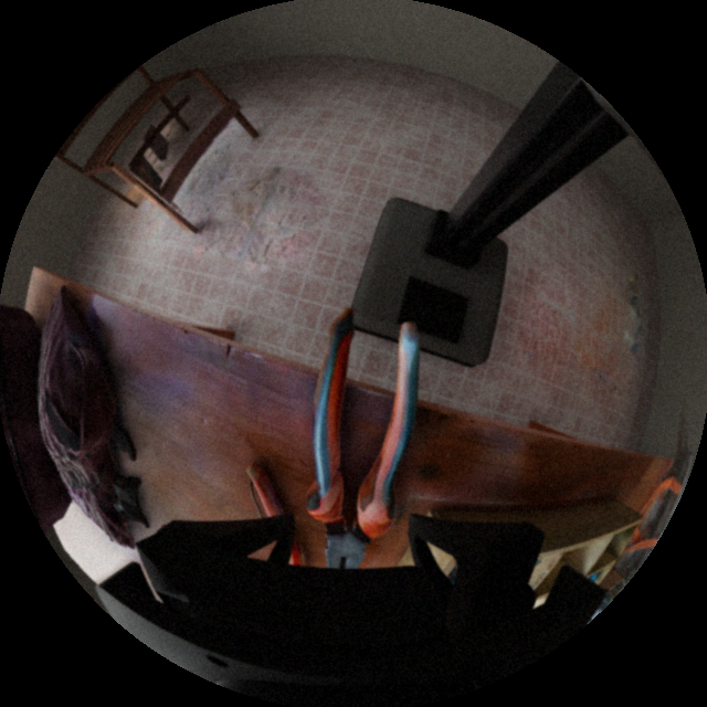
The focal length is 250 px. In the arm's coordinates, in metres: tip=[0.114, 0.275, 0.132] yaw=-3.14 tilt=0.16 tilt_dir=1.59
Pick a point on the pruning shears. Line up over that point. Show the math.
Pruning shears: at (266, 500)
Where the gripper would land: (351, 491)
Gap right in the image ≈ -0.054 m
Gap up in the image ≈ -0.003 m
Image right, in the arm's axes = (cos(yaw), sin(yaw)) = (cos(-3.14), sin(-3.14)) = (-1.000, -0.002)
Image up, in the arm's axes = (-sin(yaw), cos(yaw)) = (0.002, -1.000)
Move = gap right × image right + gap up × image up = -0.054 × (-1.000, -0.002) + (-0.003) × (0.002, -1.000) = (0.054, 0.003) m
Goal = tip + move = (0.114, 0.275) + (0.054, 0.003) = (0.168, 0.278) m
Length of the move = √(0.054² + 0.003²) = 0.054 m
Lined up already (within 0.02 m)? 0.054 ≥ 0.02, so no
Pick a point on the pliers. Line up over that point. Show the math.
Pliers: at (377, 505)
Where the gripper would land: (351, 491)
Gap right in the image ≈ 0.014 m
Gap up in the image ≈ 0.006 m (as if seen from straight overhead; perspective puts the point's pixel below the landing spot)
Image right, in the arm's axes = (cos(yaw), sin(yaw)) = (cos(-3.14), sin(-3.14)) = (-1.000, -0.002)
Image up, in the arm's axes = (-sin(yaw), cos(yaw)) = (0.002, -1.000)
Move = gap right × image right + gap up × image up = 0.014 × (-1.000, -0.002) + 0.006 × (0.002, -1.000) = (-0.014, -0.006) m
Goal = tip + move = (0.114, 0.275) + (-0.014, -0.006) = (0.100, 0.269) m
Length of the move = √((-0.014)² + (-0.006)²) = 0.015 m
Lined up already (within 0.02 m)? 0.015 < 0.02, so yes
